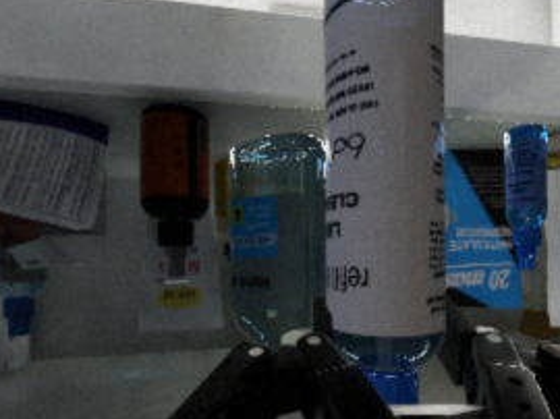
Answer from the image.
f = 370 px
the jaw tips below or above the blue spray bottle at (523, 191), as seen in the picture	Below.
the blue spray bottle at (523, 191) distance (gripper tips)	22.6 cm.
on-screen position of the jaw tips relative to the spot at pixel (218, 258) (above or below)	Below.
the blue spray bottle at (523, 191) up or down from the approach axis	Up.
